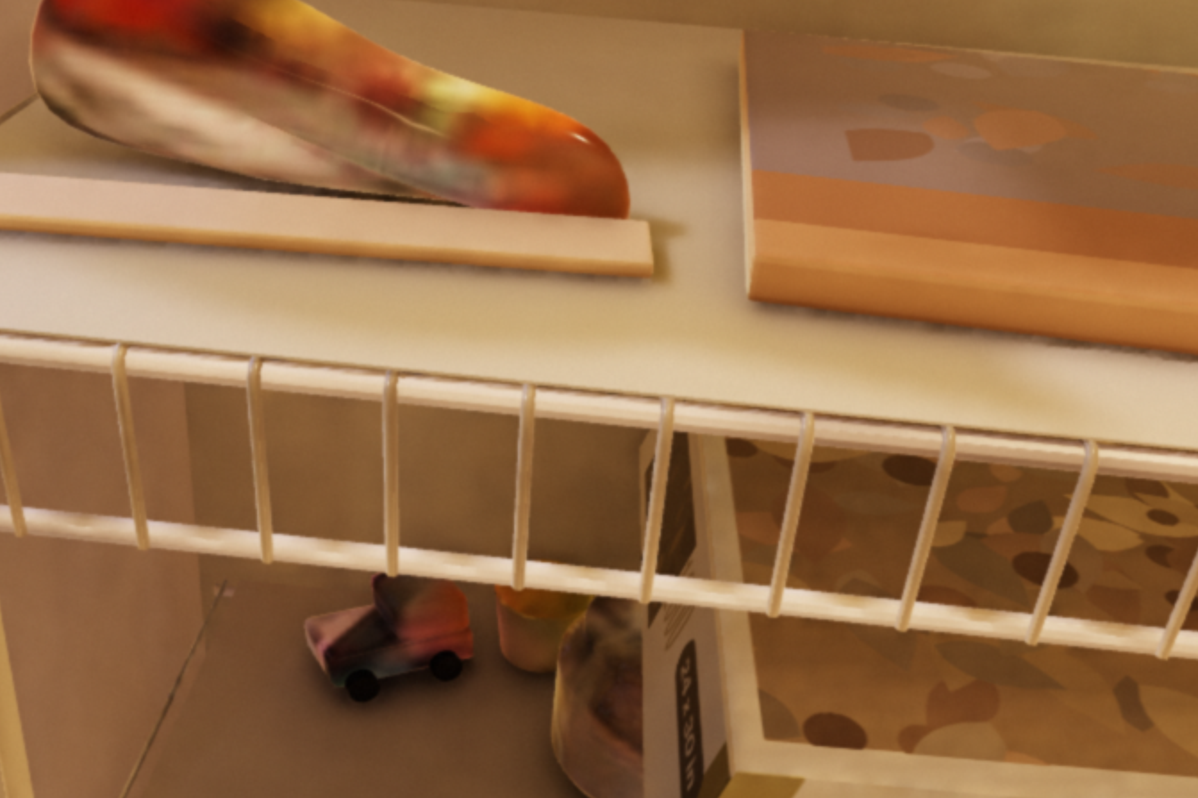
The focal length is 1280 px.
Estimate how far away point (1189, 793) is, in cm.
33.2
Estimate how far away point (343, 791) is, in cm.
52.3
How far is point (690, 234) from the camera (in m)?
0.30
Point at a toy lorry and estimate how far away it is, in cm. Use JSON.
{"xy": [420, 613], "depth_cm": 57.0}
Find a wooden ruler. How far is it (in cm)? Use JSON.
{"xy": [634, 254], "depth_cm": 27.6}
